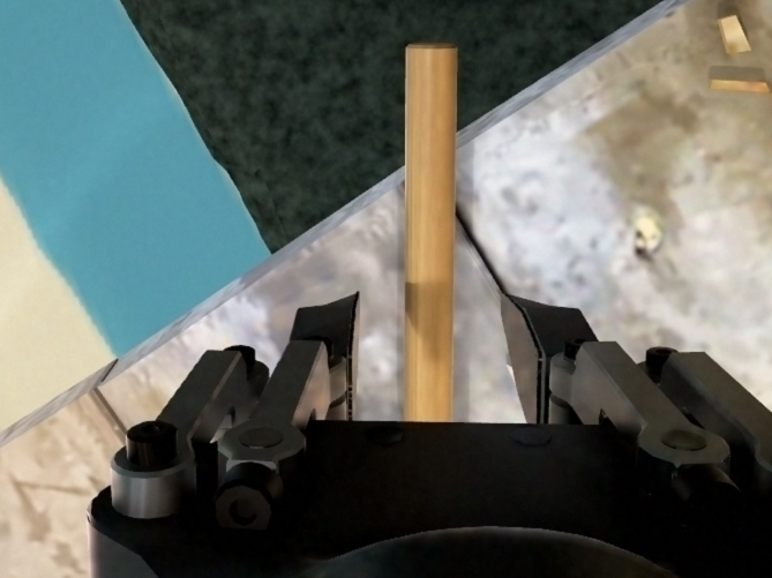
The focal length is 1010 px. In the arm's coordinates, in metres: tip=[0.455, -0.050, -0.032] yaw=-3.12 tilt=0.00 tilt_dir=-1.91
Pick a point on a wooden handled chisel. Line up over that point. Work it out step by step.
Wooden handled chisel: pixel (434, 237)
Going straight down, the gripper lands at: (428, 289)
Gap right in the picture ≈ 0.001 m
Gap up in the picture ≈ 0.014 m
Picture right, in the arm's axes = (cos(yaw), sin(yaw)) = (cos(-3.12), sin(-3.12)) = (-1.000, -0.022)
Picture up, in the arm's axes = (-sin(yaw), cos(yaw)) = (0.022, -1.000)
Move = gap right * picture right + gap up * picture up = 0.001 * (-1.000, -0.022) + 0.014 * (0.022, -1.000) = (-0.001, -0.014) m
Target = tip + move = (0.455, -0.050) + (-0.001, -0.014) = (0.454, -0.064) m
Distance to move = sqrt((-0.001)^2 + (-0.014)^2) = 0.014 m
Lined up before the move (within 0.02 m)? 0.014 < 0.02, so yes
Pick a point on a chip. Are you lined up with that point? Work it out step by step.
Chip: pixel (734, 44)
Going straight down, the gripper lands at: (428, 289)
Gap right in the picture ≈ 0.074 m
Gap up in the picture ≈ 0.059 m
Picture right, in the arm's axes = (cos(yaw), sin(yaw)) = (cos(-3.12), sin(-3.12)) = (-1.000, -0.022)
Picture up, in the arm's axes = (-sin(yaw), cos(yaw)) = (0.022, -1.000)
Move = gap right * picture right + gap up * picture up = 0.074 * (-1.000, -0.022) + 0.059 * (0.022, -1.000) = (-0.073, -0.061) m
Target = tip + move = (0.455, -0.050) + (-0.073, -0.061) = (0.382, -0.111) m
Distance to move = sqrt((-0.073)^2 + (-0.061)^2) = 0.095 m
Lined up (within 0.02 m)? 0.095 >= 0.02, so no
